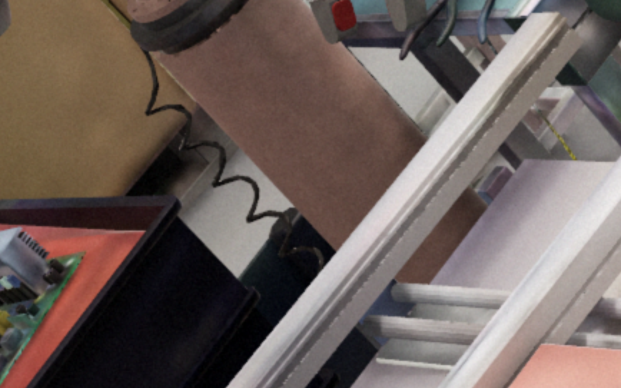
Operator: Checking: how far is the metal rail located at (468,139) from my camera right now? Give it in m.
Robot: 3.85 meters
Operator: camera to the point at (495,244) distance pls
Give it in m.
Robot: 3.86 meters
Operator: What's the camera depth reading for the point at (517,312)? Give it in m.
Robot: 3.50 meters
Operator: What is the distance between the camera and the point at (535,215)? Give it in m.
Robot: 3.84 meters
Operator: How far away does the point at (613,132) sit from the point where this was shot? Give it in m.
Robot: 4.08 meters
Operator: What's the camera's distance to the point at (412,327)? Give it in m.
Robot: 3.76 meters
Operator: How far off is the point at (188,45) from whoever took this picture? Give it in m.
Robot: 4.15 meters
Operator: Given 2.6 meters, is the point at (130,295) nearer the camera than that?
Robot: No
